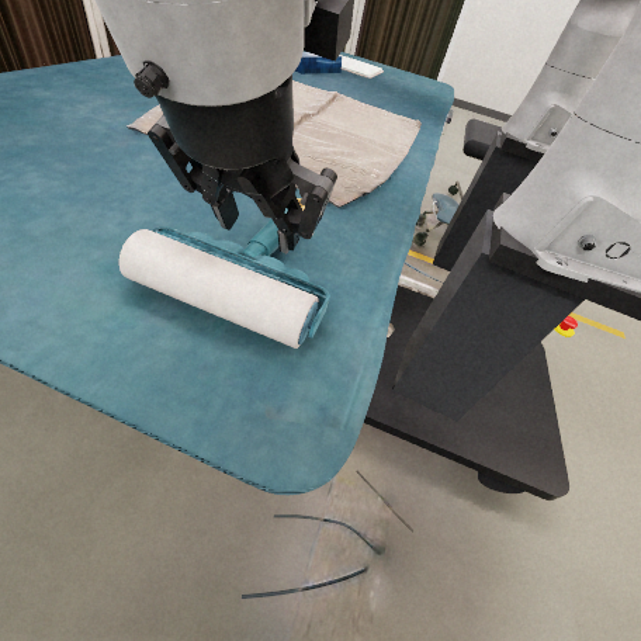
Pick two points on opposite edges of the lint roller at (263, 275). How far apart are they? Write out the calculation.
Real size ≈ 17.3 cm
Edge pixels: (153, 229), (328, 303)
Size in pixels = √((328 − 153)² + (303 − 229)²) = 190 px
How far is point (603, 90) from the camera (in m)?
0.345
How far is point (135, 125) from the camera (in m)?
0.497
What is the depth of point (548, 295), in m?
0.451
